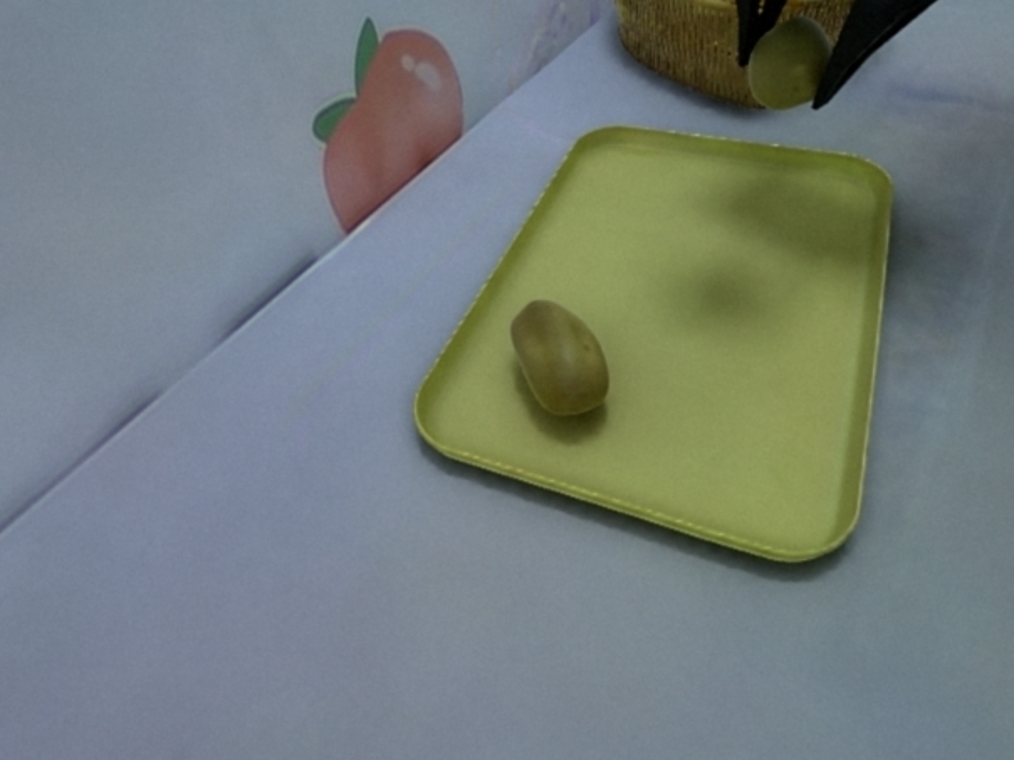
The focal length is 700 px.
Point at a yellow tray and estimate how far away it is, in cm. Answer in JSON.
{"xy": [662, 252], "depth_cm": 44.4}
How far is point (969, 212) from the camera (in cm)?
44.7
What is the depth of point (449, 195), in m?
0.511
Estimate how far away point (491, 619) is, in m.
0.299
